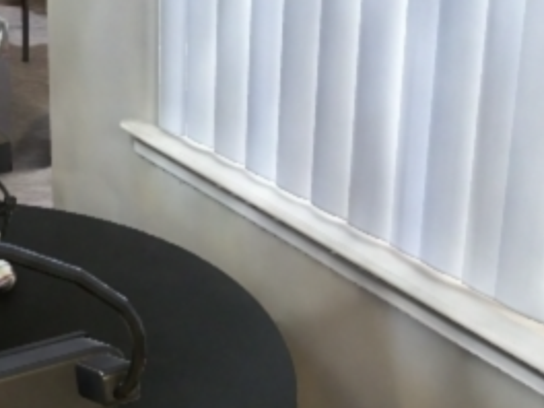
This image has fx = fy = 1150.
Is the distance from the camera to point (x=97, y=114) smaller than the distance from the camera to point (x=320, y=341)? Reply YES or NO. NO
What depth does the camera see point (x=330, y=306) at? Give it in m. Just the number. 1.53
From this vantage point, how far off is point (x=52, y=85)? Give it in m. Just the number. 2.11
Point (x=69, y=134) is how far from the camera? Give it in m. Just the number. 2.09
Tell which is farther away: point (x=93, y=384) or point (x=213, y=336). point (x=213, y=336)
Estimate the distance that separates point (x=213, y=336) and point (x=69, y=134). Give it in m. Just the number. 0.74
What is the distance between point (x=93, y=384) and point (x=97, y=114), measured point to point? Give it in m. Just the number. 1.53
